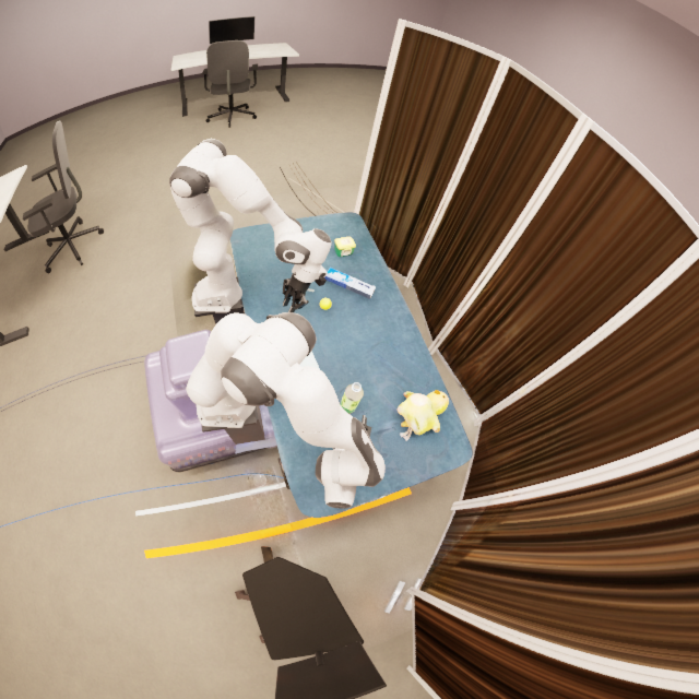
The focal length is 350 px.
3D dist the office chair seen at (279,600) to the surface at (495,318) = 5.4 ft.
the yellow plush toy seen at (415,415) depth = 4.0 ft.
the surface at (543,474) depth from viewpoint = 3.9 ft.
